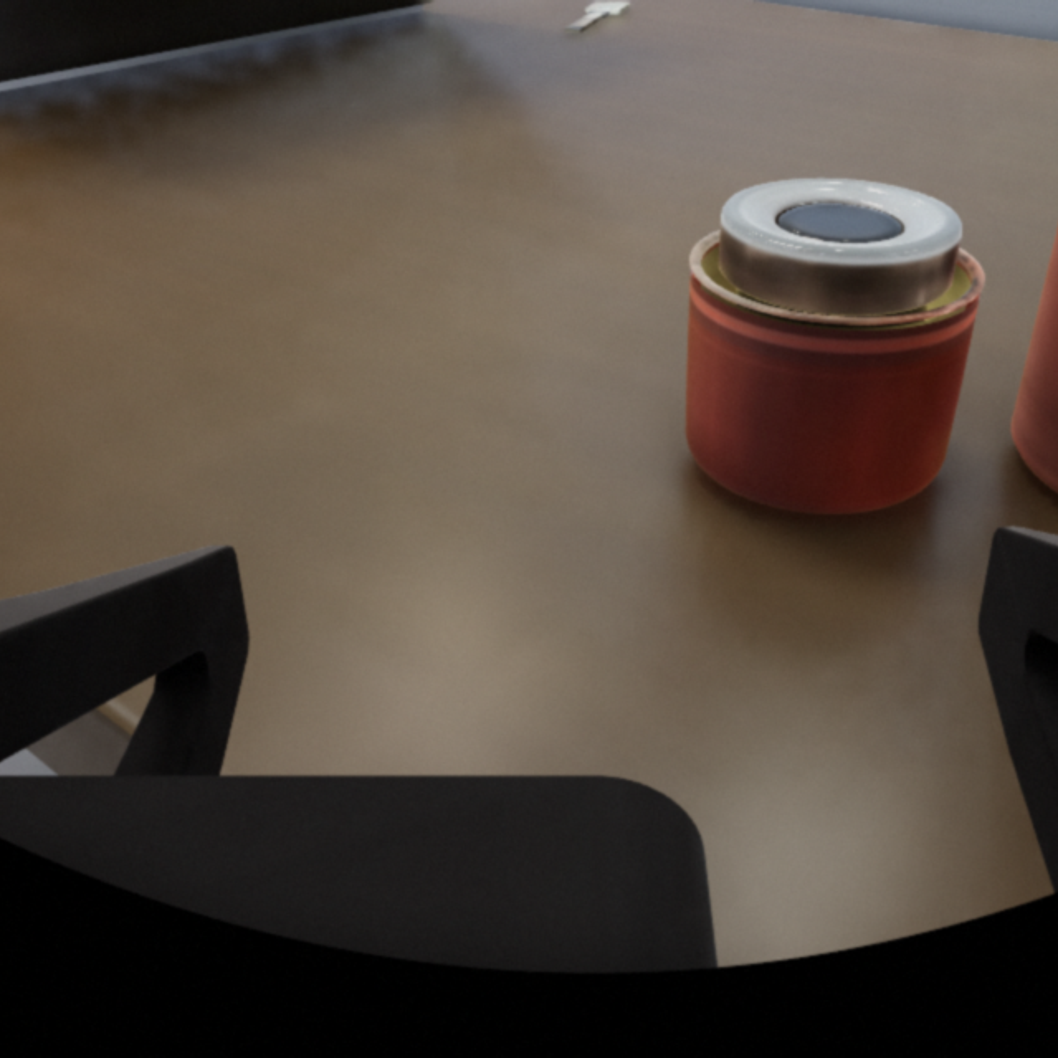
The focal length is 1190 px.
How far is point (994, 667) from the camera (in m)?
0.137
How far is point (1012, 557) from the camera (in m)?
0.131
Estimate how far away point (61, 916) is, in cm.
1.6
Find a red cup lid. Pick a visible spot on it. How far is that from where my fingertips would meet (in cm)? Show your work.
Where the fingertips would meet: at (610, 586), depth ≈ 14.2 cm
Red cup lid: at (822, 427), depth ≈ 24.8 cm
Forward = object depth - fingertip depth = 24.8 - 14.2 = 10.6 cm
Right of the fingertips ≈ 4.6 cm
Down from the fingertips ≈ -2.8 cm
Straight-line distance = √(forward² + right² + down²) = √(10.6² + 4.6² + (-2.8)²) = 11.9 cm
